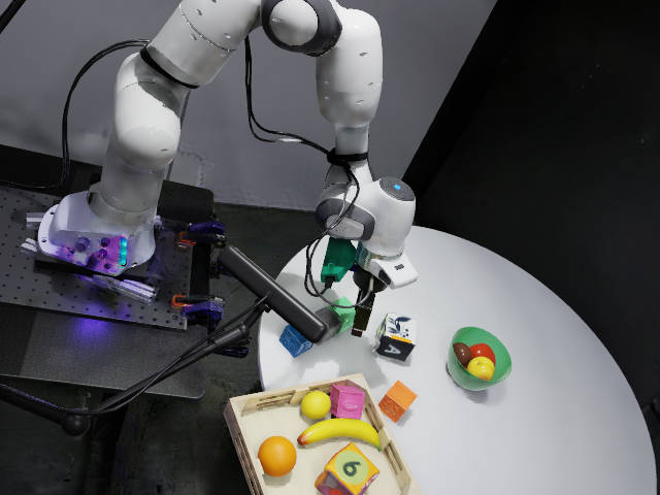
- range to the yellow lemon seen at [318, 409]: 1.4m
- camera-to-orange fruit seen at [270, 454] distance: 1.2m
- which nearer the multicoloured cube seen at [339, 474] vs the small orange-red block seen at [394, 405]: the multicoloured cube
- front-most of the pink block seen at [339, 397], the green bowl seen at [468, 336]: the pink block
